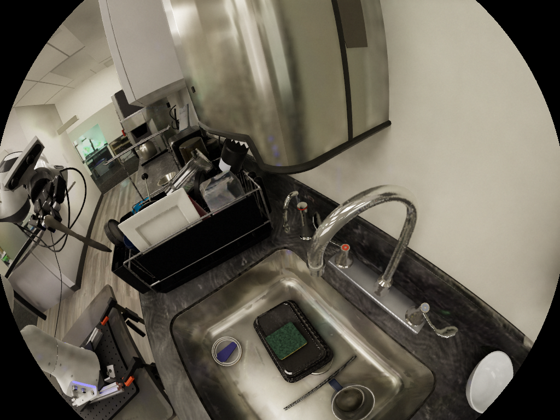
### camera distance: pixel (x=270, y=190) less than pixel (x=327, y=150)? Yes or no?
no

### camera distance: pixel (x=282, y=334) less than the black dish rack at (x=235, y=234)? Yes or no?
yes

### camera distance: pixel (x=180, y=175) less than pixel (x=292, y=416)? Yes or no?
no

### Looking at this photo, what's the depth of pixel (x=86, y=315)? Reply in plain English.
About 42.1cm.

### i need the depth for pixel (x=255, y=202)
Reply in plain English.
Pixel (x=255, y=202) sits about 47.0cm away.

